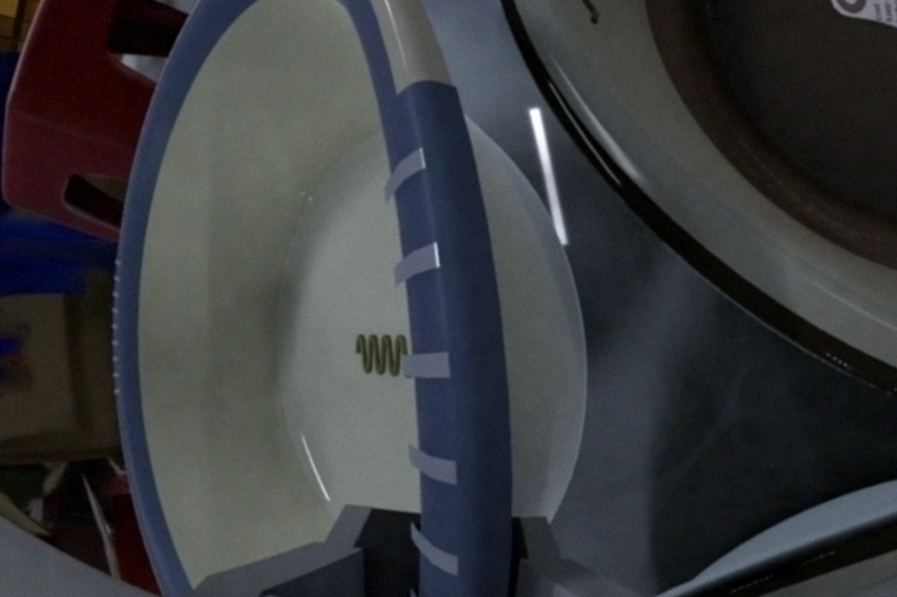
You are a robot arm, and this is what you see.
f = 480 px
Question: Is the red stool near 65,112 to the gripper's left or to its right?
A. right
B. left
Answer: B.

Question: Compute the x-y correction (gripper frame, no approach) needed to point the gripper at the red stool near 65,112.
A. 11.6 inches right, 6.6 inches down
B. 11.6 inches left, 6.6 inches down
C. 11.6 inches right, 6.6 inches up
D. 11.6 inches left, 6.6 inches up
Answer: D.

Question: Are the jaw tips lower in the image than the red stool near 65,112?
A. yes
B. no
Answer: A.

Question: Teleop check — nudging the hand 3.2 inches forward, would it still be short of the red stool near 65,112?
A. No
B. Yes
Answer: B.

